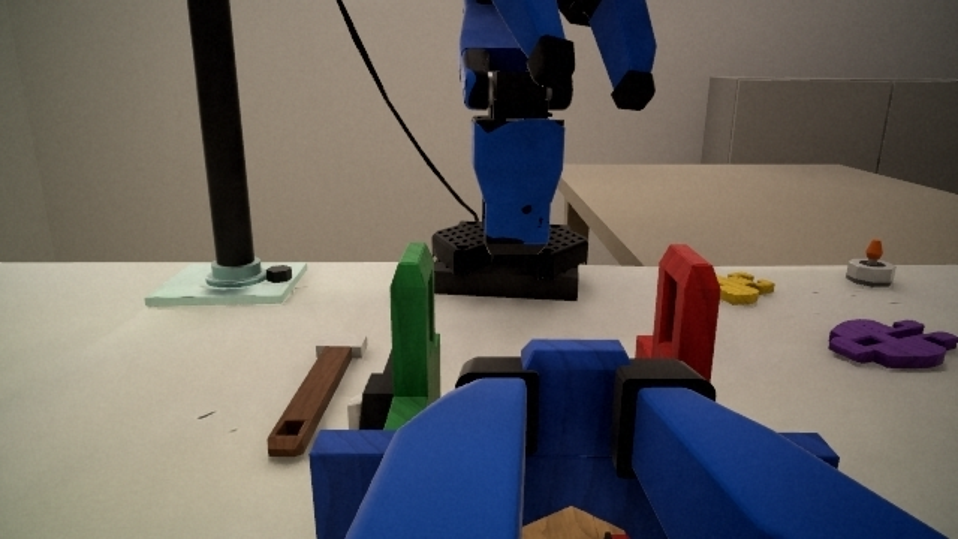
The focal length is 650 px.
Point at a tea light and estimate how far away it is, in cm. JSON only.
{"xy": [880, 277], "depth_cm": 45.9}
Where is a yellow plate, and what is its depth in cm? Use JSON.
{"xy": [744, 286], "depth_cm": 43.8}
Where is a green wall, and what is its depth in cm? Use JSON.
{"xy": [410, 382], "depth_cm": 13.2}
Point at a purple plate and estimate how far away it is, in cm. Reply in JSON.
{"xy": [852, 345], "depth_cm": 34.6}
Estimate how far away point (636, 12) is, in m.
0.25
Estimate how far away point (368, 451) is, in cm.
9.9
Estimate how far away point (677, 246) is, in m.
0.14
